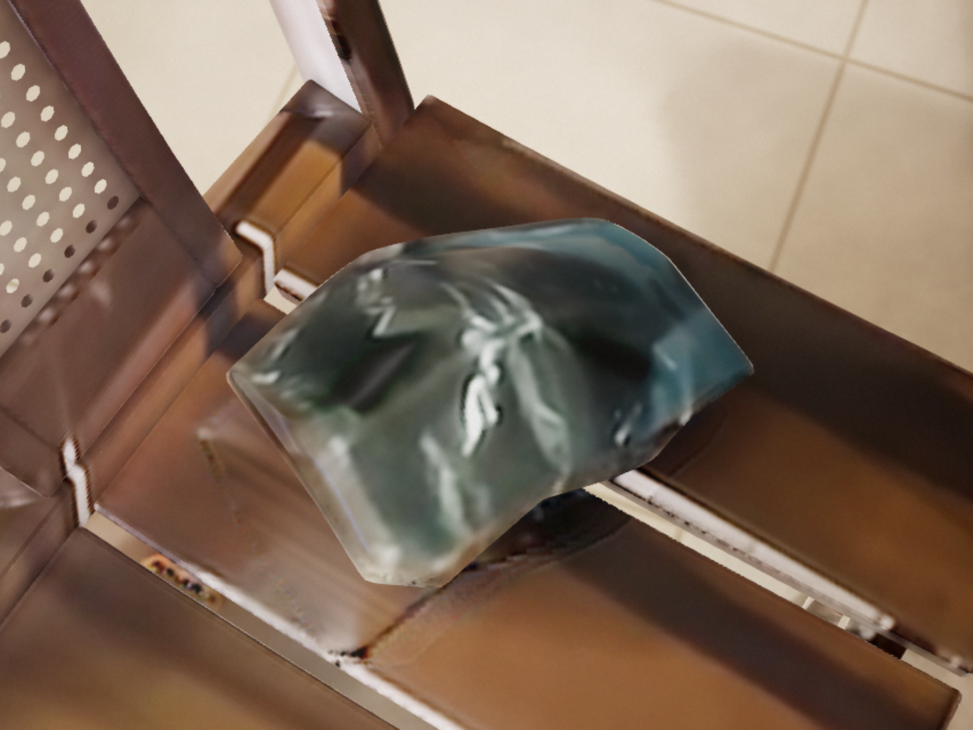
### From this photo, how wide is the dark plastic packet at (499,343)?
Just about 13.8 centimeters.

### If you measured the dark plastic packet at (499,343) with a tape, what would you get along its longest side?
Around 19.4 centimeters long.

